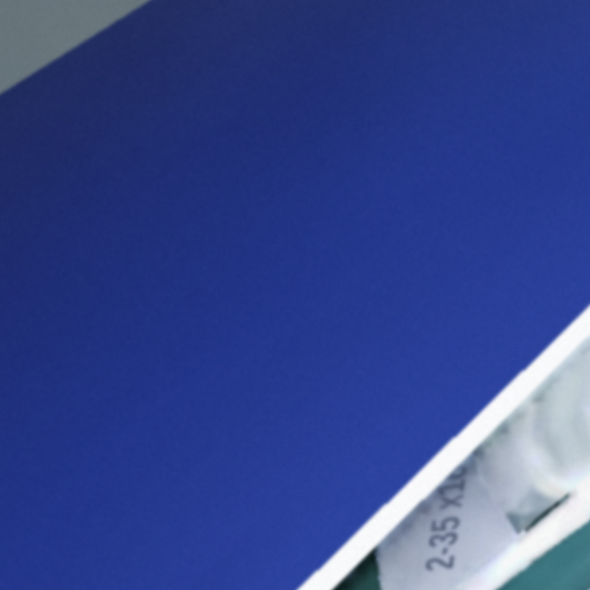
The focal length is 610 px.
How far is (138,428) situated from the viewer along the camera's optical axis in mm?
356

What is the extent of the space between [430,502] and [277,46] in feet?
1.558

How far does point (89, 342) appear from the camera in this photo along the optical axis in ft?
1.366

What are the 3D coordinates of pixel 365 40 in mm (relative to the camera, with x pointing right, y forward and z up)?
(63, 546, 200)

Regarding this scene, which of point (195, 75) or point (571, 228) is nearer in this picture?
point (571, 228)

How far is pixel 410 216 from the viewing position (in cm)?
39.5

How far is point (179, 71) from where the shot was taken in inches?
23.83

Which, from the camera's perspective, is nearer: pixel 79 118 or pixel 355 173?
pixel 355 173

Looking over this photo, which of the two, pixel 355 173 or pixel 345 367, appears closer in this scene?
pixel 345 367

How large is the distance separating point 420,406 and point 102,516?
17.4cm

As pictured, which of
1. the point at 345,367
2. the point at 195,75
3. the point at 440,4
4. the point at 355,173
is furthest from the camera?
the point at 195,75

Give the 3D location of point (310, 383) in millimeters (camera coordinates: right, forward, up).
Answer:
(9, 335, -49)

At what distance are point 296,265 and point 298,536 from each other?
0.585 feet

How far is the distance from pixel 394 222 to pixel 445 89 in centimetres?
13.5

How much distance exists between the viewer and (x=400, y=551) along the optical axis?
63.3cm

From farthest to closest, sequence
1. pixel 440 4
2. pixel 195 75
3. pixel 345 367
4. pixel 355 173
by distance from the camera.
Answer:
pixel 195 75 > pixel 440 4 > pixel 355 173 > pixel 345 367

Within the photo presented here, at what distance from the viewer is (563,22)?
1.564 feet

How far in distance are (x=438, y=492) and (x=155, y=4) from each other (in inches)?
22.66

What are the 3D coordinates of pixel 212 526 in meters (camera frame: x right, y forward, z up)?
(-0.041, 0.298, -0.114)

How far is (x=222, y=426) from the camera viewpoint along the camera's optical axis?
337mm

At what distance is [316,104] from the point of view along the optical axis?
50.8cm

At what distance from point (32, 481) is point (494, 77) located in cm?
40.1

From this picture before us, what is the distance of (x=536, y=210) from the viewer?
1.188ft
